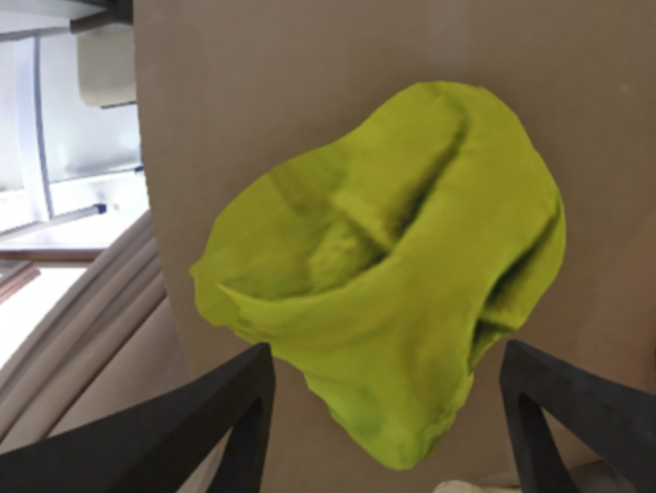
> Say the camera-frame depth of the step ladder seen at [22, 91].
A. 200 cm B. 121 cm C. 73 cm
C.
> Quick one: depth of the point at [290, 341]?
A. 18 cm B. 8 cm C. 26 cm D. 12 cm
D.
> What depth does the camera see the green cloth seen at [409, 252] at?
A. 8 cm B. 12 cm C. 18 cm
B.
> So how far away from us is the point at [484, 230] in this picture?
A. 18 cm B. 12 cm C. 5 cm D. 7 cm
B.
